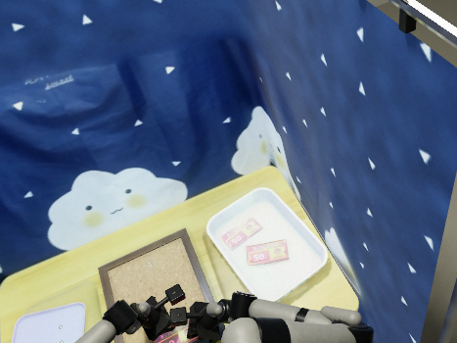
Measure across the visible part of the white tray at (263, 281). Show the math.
Physical size ≈ 25.7 cm
Edges: (232, 268), (300, 218)
Apparent size = sqrt((300 - 232)^2 + (268 - 218)^2) = 84 px
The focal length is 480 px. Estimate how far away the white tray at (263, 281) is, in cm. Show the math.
Distance = focal length * physical size / apparent size = 480 * 25.7 / 84 = 146.9 cm
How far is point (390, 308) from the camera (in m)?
1.14
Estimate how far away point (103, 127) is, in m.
1.39
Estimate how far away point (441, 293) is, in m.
2.06
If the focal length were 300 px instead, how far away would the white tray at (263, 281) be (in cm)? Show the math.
Distance = focal length * physical size / apparent size = 300 * 25.7 / 84 = 91.8 cm
